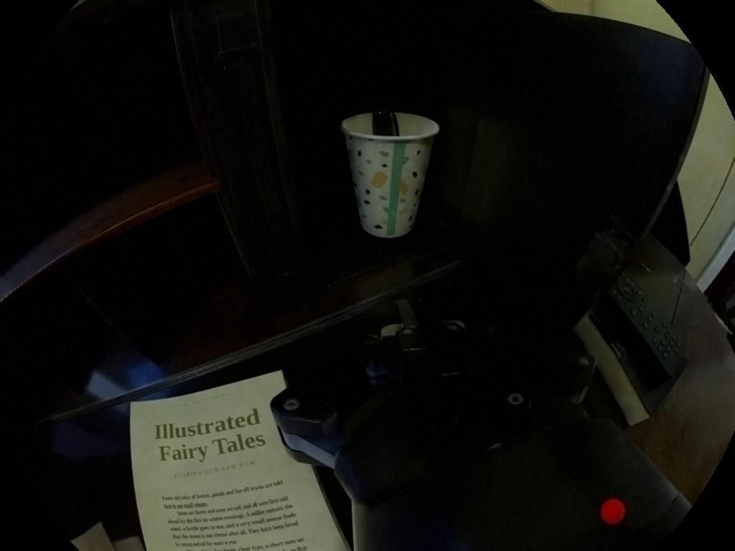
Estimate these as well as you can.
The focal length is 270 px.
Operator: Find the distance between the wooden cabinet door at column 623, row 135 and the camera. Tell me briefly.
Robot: Depth: 7.0 cm.
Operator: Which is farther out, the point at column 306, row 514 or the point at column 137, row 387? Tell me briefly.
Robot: Farther: the point at column 137, row 387
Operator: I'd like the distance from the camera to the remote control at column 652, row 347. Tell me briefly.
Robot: The depth is 12.4 cm.
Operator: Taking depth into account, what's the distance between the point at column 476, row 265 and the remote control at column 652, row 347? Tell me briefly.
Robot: It's about 17.5 cm.
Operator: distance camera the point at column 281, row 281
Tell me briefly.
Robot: About 19.6 cm.
